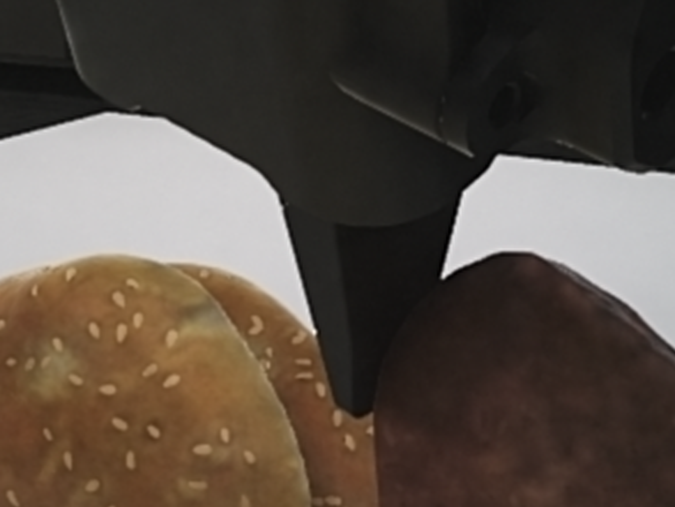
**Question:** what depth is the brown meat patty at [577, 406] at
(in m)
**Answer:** about 0.284 m

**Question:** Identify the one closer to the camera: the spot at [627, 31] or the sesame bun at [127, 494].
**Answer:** the spot at [627, 31]

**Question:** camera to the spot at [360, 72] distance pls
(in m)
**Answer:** about 0.172 m

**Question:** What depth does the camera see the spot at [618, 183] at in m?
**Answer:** about 0.993 m

